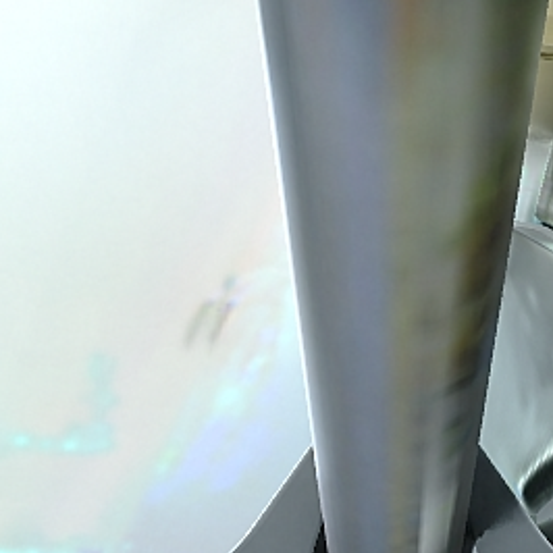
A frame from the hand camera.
depth order the spot at [466, 504] vs the spot at [323, 292] - farther = the spot at [466, 504]
spatial distance the spot at [323, 292] to the spot at [468, 96] = 2 cm
depth to the spot at [323, 387] = 6 cm
the spot at [468, 96] distance from lens = 3 cm
farther target (the spot at [462, 520], the spot at [543, 385]) = the spot at [543, 385]
measured depth of the spot at [371, 42] = 3 cm
